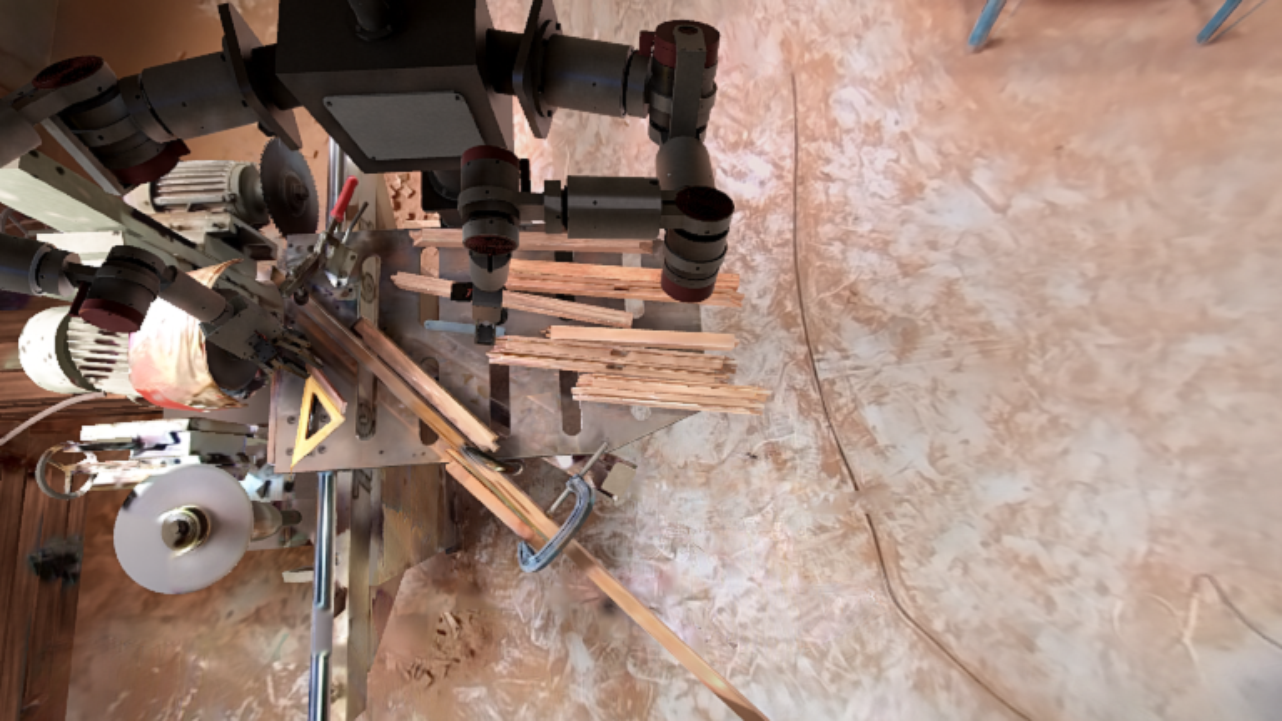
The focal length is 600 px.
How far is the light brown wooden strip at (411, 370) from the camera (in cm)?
127.5
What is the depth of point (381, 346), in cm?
123.9
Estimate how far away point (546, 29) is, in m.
0.871
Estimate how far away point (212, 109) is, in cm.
87.9
